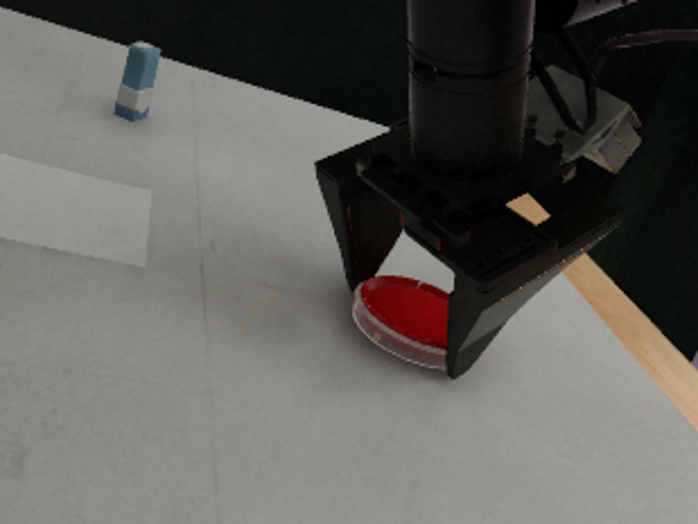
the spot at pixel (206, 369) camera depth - 36.6 centimetres.
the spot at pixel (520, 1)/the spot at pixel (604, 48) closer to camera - The spot at pixel (520, 1).
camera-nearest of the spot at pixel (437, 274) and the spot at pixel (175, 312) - The spot at pixel (175, 312).
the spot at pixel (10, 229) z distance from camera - 42.1 centimetres.
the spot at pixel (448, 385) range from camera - 42.1 centimetres.
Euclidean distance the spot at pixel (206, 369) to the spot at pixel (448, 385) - 12.9 centimetres.
